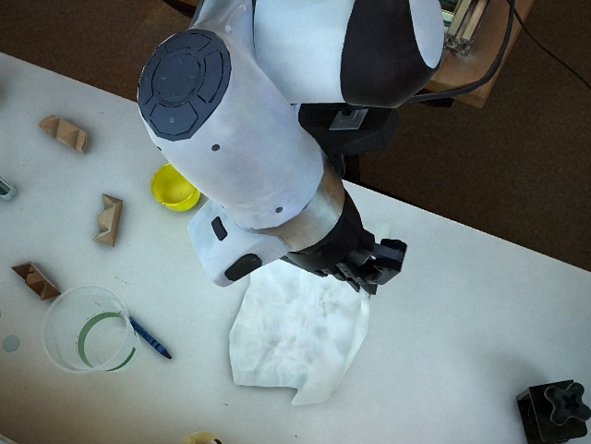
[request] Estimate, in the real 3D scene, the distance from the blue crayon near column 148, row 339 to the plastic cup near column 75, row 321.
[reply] approx. 88 millimeters
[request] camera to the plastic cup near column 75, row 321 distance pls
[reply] approx. 808 millimeters
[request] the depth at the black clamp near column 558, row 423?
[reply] approx. 669 millimeters
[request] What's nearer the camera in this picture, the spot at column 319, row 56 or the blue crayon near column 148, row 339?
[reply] the spot at column 319, row 56
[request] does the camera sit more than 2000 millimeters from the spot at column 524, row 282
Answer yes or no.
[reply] no
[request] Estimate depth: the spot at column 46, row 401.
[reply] approx. 845 millimeters
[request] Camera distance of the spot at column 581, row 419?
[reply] approx. 670 millimeters
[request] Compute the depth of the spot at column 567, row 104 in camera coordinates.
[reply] approx. 1874 millimeters
